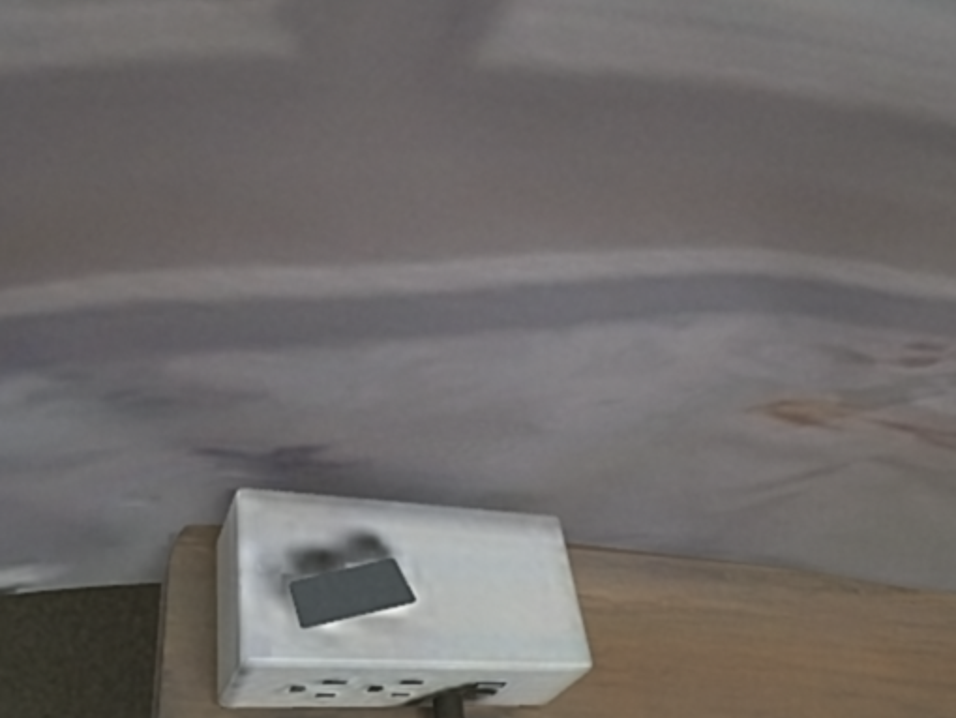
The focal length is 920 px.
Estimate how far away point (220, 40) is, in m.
0.20
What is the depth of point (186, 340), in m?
0.28
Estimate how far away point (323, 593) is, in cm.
33.2
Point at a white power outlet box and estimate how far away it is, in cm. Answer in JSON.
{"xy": [379, 595], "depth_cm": 34.1}
